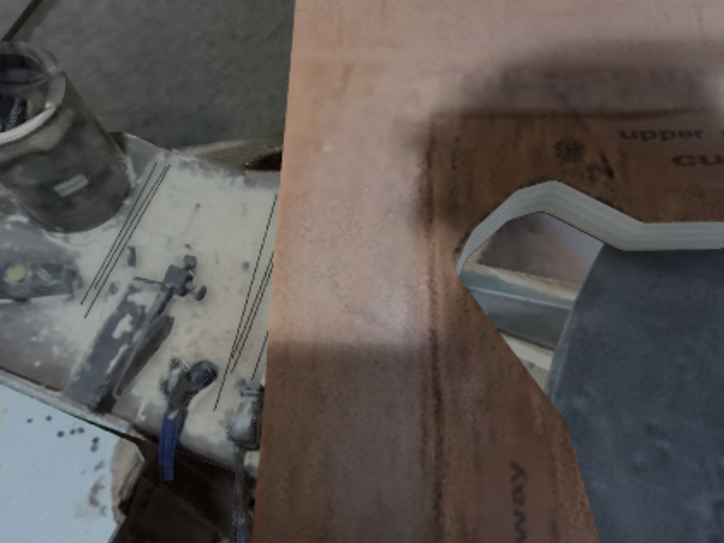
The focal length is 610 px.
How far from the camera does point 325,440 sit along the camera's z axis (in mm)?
103

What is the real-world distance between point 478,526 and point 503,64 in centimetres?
9.7

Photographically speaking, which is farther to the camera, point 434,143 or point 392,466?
point 434,143

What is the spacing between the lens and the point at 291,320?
11.3cm

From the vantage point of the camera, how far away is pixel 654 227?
0.118 meters

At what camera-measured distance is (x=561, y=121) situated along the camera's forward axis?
0.420ft

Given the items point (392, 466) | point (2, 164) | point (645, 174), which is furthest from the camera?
point (2, 164)

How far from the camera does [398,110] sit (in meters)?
0.132

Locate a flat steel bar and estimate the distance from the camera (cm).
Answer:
[112,349], 57.7 cm

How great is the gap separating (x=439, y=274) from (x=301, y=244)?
0.027 metres

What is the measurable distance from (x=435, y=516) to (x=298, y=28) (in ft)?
0.357

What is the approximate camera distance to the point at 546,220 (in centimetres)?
37.2

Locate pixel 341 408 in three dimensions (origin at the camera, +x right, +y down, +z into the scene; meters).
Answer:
(-0.003, 0.024, 0.105)

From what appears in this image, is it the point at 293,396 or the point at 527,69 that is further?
the point at 527,69

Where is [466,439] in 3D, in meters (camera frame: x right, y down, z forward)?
(0.018, 0.029, 0.101)

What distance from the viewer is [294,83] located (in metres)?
0.137

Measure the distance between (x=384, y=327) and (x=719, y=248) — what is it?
0.076 meters

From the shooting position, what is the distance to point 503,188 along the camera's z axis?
0.122 meters

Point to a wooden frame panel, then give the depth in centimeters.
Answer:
(410, 463), 10.0 centimeters
